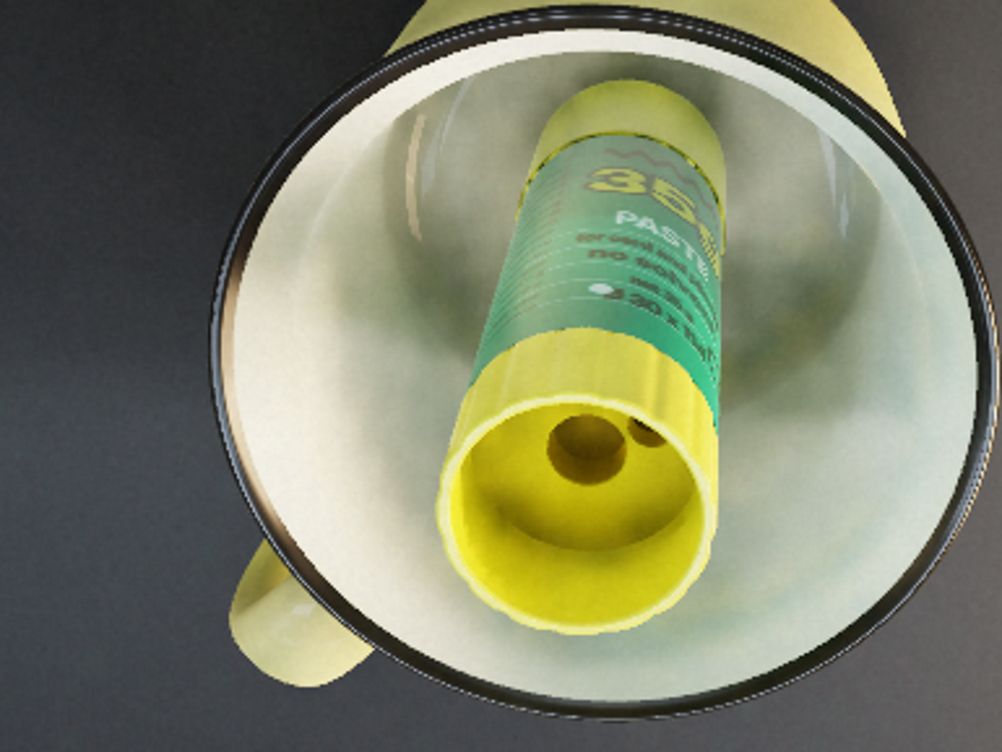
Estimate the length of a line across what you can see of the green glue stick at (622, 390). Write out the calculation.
Physical size ≈ 2.8 cm
Edge pixels: (476, 354), (718, 415)
Size in pixels = √((718 − 476)² + (415 − 354)²) = 250 px
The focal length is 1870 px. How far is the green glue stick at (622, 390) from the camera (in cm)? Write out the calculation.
Depth = focal length × physical size ÷ size in pixels = 1870 × 2.8 ÷ 250 = 20.9 cm
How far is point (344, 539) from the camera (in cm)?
24.4
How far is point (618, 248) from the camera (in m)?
0.226
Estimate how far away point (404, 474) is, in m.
0.265
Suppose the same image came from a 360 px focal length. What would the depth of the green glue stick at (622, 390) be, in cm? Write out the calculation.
Depth = focal length × physical size ÷ size in pixels = 360 × 2.8 ÷ 250 = 4.0 cm
